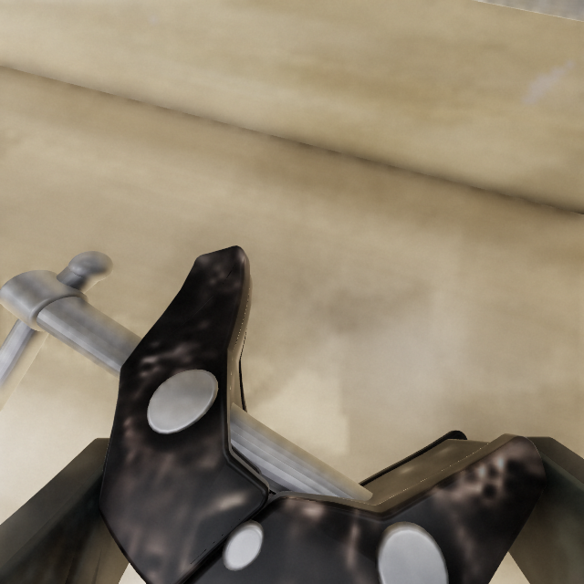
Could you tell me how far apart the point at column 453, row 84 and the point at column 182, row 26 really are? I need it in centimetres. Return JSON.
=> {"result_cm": 10.4}
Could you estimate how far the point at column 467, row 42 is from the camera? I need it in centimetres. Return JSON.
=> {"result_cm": 9.7}
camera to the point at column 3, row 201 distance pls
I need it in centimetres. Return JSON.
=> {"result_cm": 13.8}
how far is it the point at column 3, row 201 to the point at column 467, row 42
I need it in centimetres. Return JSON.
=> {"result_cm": 19.2}
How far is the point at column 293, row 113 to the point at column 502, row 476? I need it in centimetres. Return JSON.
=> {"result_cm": 14.6}
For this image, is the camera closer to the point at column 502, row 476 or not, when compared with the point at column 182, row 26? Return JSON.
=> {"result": true}
